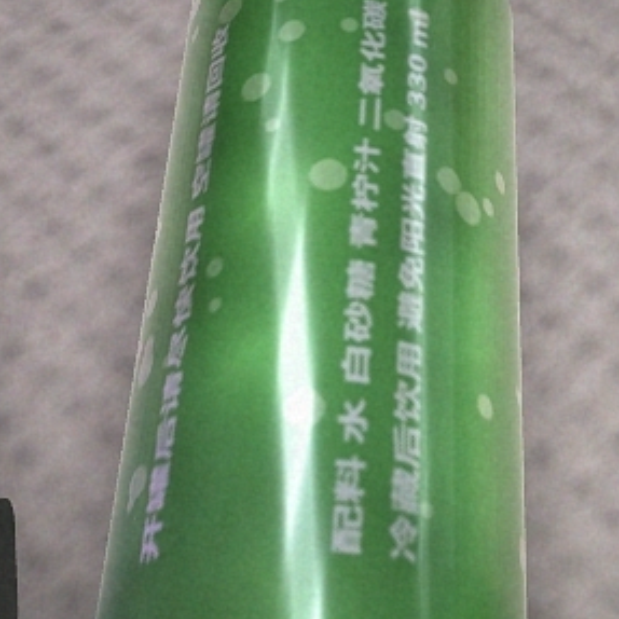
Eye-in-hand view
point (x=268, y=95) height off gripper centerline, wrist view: 6.0 centimeters up
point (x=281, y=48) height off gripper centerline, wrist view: 6.6 centimeters up
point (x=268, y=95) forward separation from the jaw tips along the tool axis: 2.2 centimeters
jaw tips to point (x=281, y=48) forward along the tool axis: 2.8 centimeters
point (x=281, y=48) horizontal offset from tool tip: 1.0 centimeters left
